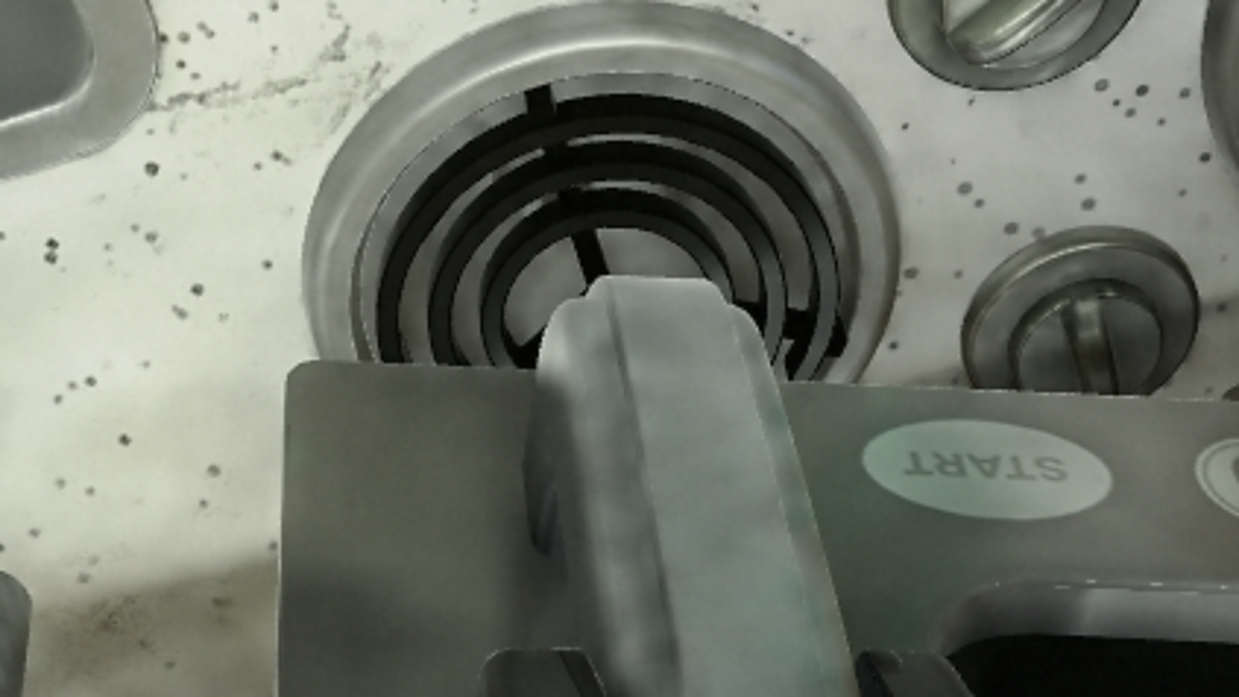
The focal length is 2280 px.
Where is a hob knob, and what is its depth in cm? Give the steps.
Location: (1091, 344)
Edges: (1011, 336), (1165, 336)
Apparent size = 1165 − 1011 = 154 px
Actual size ≈ 3.4 cm
Depth = focal length × actual size / apparent size = 2280 × 3.4 / 154 = 50.3 cm
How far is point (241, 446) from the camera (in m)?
0.558
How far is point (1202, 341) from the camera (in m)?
0.534
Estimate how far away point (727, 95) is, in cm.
48.7
